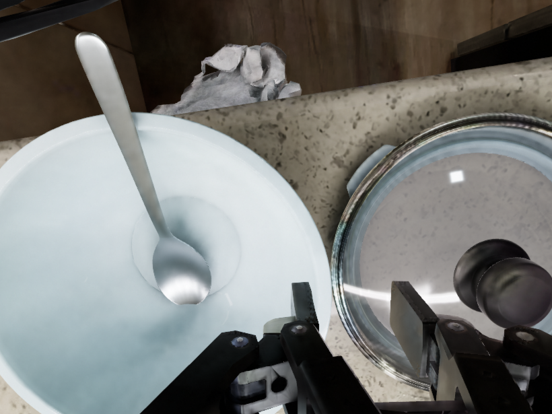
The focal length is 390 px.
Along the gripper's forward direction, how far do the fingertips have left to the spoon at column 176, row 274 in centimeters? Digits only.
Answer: 10.4
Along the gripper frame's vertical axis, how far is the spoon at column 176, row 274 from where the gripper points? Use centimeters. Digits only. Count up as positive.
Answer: -2.9
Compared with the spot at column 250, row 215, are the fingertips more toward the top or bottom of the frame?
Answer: bottom
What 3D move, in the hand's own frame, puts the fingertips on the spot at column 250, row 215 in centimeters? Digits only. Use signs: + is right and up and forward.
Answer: (-4.8, +1.6, +9.5)
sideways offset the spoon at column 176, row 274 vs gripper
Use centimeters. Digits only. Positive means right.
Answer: -10.1
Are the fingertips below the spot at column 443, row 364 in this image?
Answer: no
